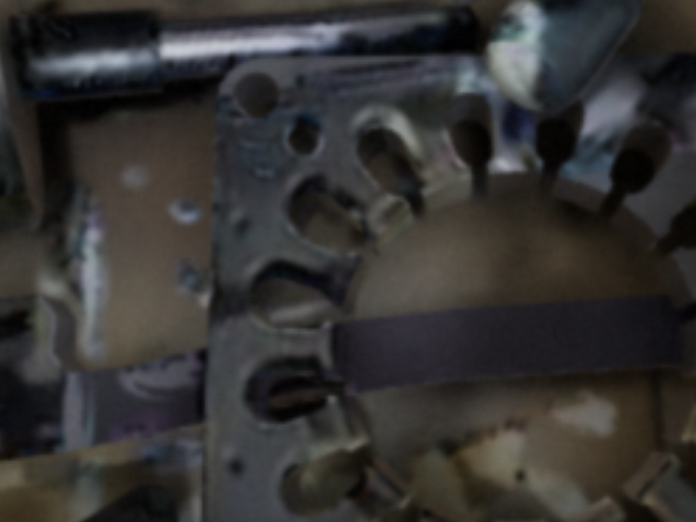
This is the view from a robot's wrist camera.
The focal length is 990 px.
<question>How far does the camera sit from the square stator plate at 688,127?
A) 63 mm
B) 226 mm
C) 120 mm</question>
<answer>C</answer>
<question>What distance is the spot at 366,338 from the camera at?
A) 20 mm
B) 71 mm
C) 132 mm
D) 38 mm</question>
<answer>C</answer>
<question>I'd like to know the distance between the square stator plate at 688,127 and the spot at 324,85.
A) 152 mm
B) 26 mm
C) 84 mm
D) 46 mm</question>
<answer>D</answer>
<question>Between the spot at 517,514 and the spot at 54,96, what's the distance?
A) 14 mm
B) 81 mm
C) 45 mm
D) 25 mm</question>
<answer>B</answer>
<question>Depth to the spot at 242,366, please.
A) 38 mm
B) 68 mm
C) 21 mm
D) 122 mm</question>
<answer>D</answer>
<question>What's the z-distance of the spot at 442,399 from the camera?
A) 215 mm
B) 137 mm
C) 87 mm</question>
<answer>B</answer>
<question>Estimate the camera's range to the spot at 324,85.
A) 64 mm
B) 32 mm
C) 126 mm</question>
<answer>C</answer>
<question>please estimate depth for the spot at 54,96
A) 128 mm
B) 64 mm
C) 259 mm</question>
<answer>A</answer>
